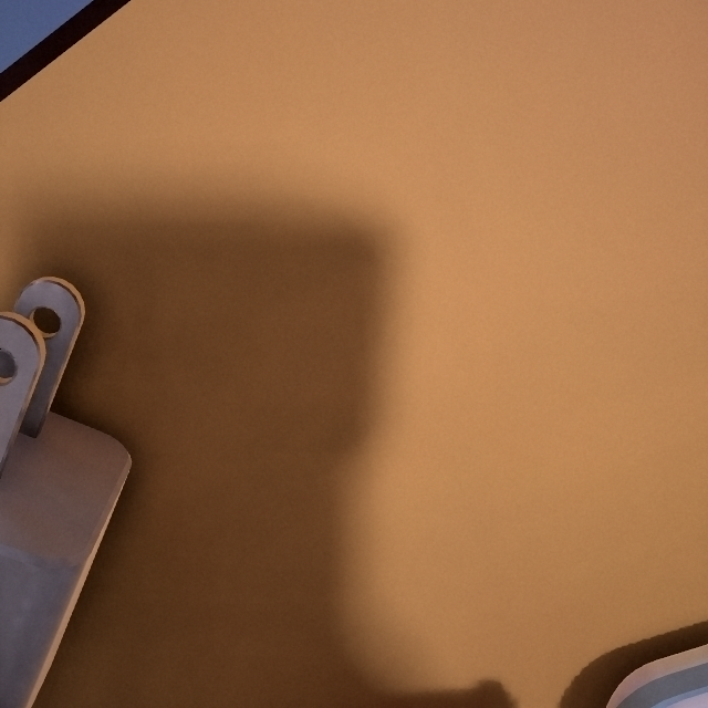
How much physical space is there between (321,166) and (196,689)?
65mm

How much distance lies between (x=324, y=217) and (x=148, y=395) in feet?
0.090

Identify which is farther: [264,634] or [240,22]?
[264,634]

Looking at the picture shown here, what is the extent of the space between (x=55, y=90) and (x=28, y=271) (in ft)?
0.061

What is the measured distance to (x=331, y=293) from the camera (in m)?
0.088

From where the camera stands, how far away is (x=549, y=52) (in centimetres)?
8.1

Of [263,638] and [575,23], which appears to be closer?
[575,23]

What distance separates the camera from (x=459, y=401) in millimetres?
92

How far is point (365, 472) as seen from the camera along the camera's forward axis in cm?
9.4

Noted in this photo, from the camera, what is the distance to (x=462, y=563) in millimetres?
98

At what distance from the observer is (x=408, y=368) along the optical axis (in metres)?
0.090

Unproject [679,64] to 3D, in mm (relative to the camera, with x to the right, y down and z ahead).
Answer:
(32, -29, 82)

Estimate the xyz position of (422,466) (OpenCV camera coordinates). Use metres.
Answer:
(0.008, 0.013, 0.094)

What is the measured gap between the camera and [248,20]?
0.260 ft

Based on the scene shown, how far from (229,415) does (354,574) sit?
0.081ft

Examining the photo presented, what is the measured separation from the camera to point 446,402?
9.2 cm

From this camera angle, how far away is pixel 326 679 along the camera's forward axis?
10.2 centimetres

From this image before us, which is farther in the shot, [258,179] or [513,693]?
[513,693]

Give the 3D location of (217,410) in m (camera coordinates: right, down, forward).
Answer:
(-0.015, 0.006, 0.091)

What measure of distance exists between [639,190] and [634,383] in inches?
0.83

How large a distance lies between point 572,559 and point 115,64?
0.243 ft
